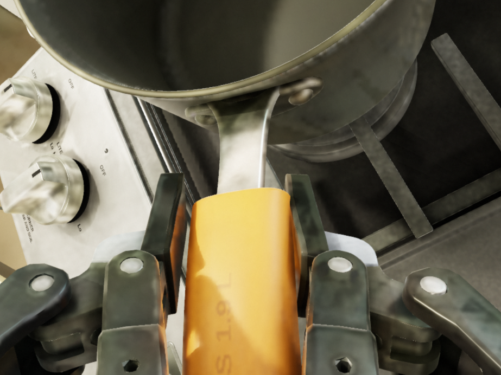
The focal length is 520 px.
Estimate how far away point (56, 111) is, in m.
0.405
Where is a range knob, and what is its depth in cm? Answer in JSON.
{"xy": [3, 109], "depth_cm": 37.9}
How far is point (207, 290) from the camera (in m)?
0.122
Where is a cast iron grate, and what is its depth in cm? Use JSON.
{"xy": [403, 228], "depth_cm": 29.6}
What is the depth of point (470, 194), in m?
0.288
